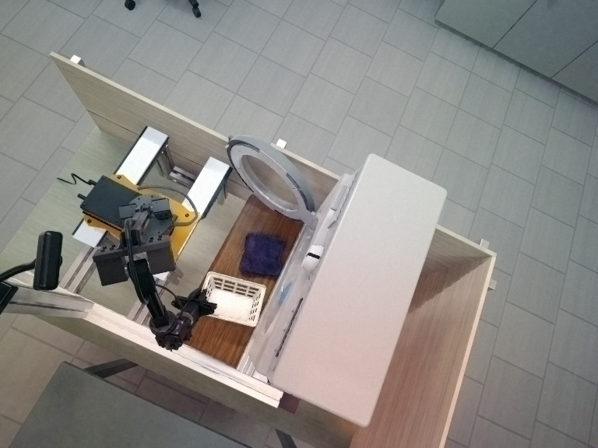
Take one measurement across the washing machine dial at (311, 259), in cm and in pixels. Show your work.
Real span ≈ 4.6 cm
Edge pixels: (305, 272), (318, 245)
Span in pixels = √((318 - 305)² + (272 - 245)²) = 30 px
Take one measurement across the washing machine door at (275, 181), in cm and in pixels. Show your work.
Real span ≈ 25.9 cm
Edge pixels: (229, 135), (312, 218)
Span in pixels = √((312 - 229)² + (218 - 135)²) = 117 px
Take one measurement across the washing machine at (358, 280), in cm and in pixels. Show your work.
Real span ≈ 37.4 cm
Edge pixels: (303, 399), (409, 171)
Span in pixels = √((409 - 303)² + (399 - 171)²) = 251 px
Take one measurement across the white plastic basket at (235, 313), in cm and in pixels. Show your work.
Real span ≈ 10.3 cm
Edge pixels: (226, 320), (236, 278)
Span in pixels = √((236 - 226)² + (320 - 278)²) = 43 px
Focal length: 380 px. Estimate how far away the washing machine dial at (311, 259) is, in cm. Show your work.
Depth = focal length × real span / span in pixels = 380 × 4.6 / 30 = 58.3 cm
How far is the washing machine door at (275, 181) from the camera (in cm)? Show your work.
Depth = focal length × real span / span in pixels = 380 × 25.9 / 117 = 84.1 cm
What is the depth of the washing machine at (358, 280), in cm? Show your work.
Depth = focal length × real span / span in pixels = 380 × 37.4 / 251 = 56.6 cm
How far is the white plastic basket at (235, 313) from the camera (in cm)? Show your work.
Depth = focal length × real span / span in pixels = 380 × 10.3 / 43 = 91.0 cm
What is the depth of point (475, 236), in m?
2.120
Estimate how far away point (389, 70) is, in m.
2.333
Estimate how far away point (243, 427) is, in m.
1.673
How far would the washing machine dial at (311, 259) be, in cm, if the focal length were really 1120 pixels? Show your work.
Depth = focal length × real span / span in pixels = 1120 × 4.6 / 30 = 171.7 cm
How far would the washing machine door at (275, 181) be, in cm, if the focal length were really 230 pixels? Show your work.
Depth = focal length × real span / span in pixels = 230 × 25.9 / 117 = 50.9 cm
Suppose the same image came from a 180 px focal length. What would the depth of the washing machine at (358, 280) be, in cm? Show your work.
Depth = focal length × real span / span in pixels = 180 × 37.4 / 251 = 26.8 cm
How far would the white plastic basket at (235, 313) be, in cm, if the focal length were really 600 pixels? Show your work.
Depth = focal length × real span / span in pixels = 600 × 10.3 / 43 = 143.7 cm
